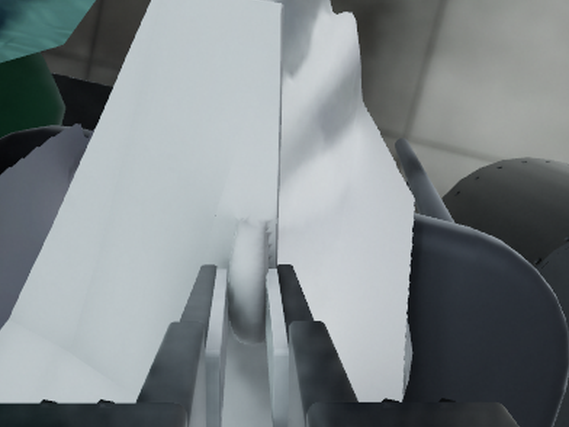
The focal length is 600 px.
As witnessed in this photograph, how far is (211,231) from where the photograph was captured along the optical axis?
0.176 meters

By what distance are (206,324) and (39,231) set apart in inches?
4.65

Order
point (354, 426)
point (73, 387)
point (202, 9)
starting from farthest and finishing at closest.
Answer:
1. point (73, 387)
2. point (202, 9)
3. point (354, 426)

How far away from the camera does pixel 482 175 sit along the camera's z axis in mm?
676

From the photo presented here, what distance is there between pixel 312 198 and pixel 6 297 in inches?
4.80

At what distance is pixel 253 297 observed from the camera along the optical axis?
15.7 centimetres

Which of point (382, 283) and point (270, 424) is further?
point (382, 283)

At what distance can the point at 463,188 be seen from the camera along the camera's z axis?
0.679 metres

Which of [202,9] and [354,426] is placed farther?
[202,9]

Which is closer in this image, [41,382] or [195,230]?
[195,230]

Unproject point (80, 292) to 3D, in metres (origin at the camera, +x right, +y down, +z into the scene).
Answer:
(-0.072, 0.028, 0.214)

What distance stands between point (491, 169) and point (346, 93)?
518mm

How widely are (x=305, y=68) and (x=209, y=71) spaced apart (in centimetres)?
4.0

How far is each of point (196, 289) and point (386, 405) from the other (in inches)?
2.90

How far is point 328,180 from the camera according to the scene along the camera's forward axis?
212 millimetres

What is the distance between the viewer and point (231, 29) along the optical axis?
17.5 centimetres

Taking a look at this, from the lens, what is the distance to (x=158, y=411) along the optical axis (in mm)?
83

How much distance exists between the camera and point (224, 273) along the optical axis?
0.535 ft

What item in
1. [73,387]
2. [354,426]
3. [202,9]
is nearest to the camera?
[354,426]

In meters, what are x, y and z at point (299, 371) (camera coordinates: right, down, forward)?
(0.002, 0.025, 0.103)

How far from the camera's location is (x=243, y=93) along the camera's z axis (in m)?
0.175

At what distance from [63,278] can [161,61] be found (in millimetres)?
86

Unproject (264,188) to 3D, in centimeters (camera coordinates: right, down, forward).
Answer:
(-0.6, -0.7, 17.0)
